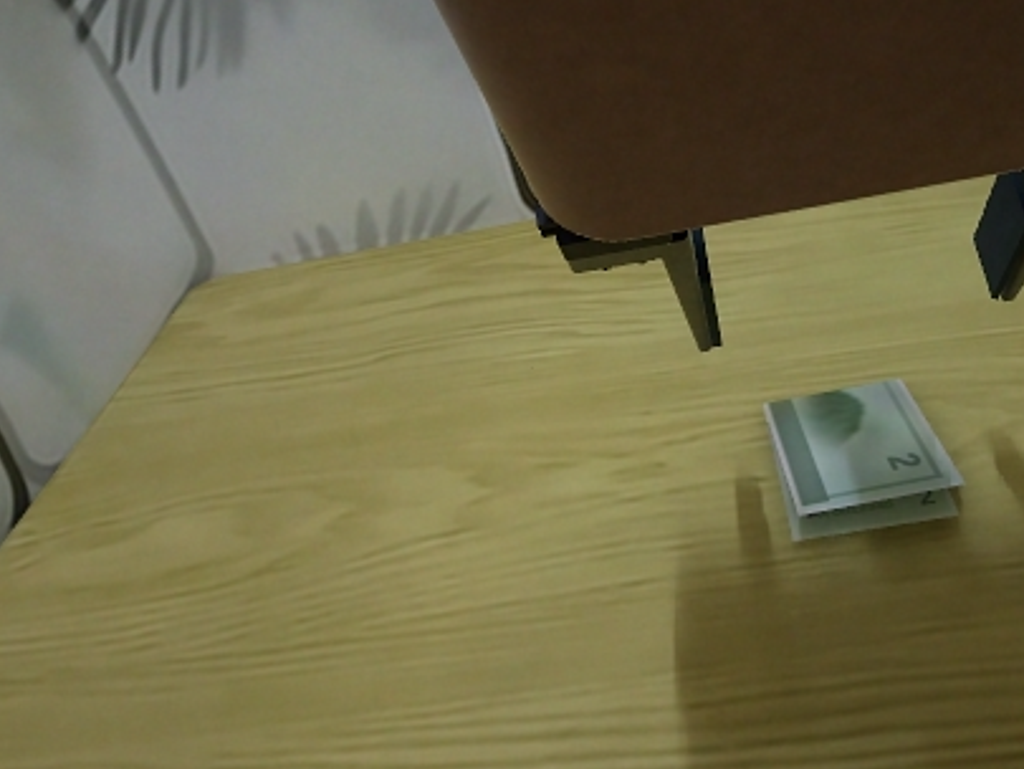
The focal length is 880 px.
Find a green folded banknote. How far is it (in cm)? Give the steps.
Position in the image: (860, 474)
Edge pixels: (779, 474), (940, 444)
Apparent size = √((940 - 779)² + (474 - 444)²) = 164 px
Actual size ≈ 5.5 cm
Depth = focal length · actual size / apparent size = 880 · 5.5 / 164 = 29.5 cm
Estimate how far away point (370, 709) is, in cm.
27.1
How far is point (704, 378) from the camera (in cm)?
36.7
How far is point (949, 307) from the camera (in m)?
0.372
